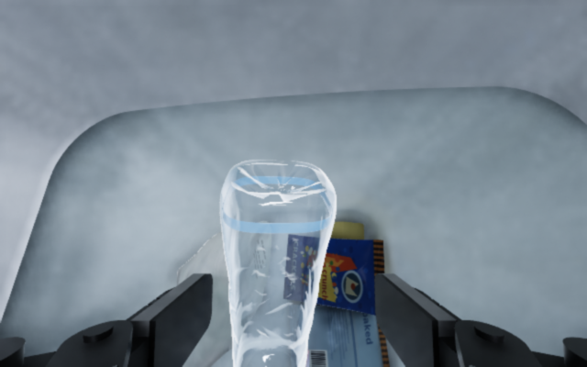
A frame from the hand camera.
To center pixel column 432, row 198 on the tool axis, the gripper moves 9.0 cm to the right and 4.2 cm up.
Expressed in the hand's own frame, the displacement to pixel column 346, row 169 is 3.5 cm to the right, 6.2 cm up and 4.3 cm forward.
Pixel column 432, row 198 lies at roughly 13.4 cm from the camera.
Relative to my fingers, pixel column 333, row 142 is on my right.
In the gripper's forward direction, the gap from the tips to pixel column 333, row 142 measures 1.1 cm.
